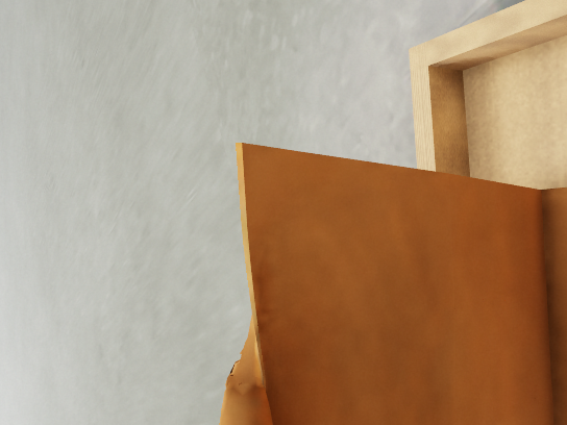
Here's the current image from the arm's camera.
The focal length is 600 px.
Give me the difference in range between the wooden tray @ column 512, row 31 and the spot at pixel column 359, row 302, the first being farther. 0.066 metres
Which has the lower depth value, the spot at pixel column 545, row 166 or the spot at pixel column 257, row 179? the spot at pixel column 257, row 179
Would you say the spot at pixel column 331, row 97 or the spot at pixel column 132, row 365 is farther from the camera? the spot at pixel column 132, row 365
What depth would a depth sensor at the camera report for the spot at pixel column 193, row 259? 0.415 metres
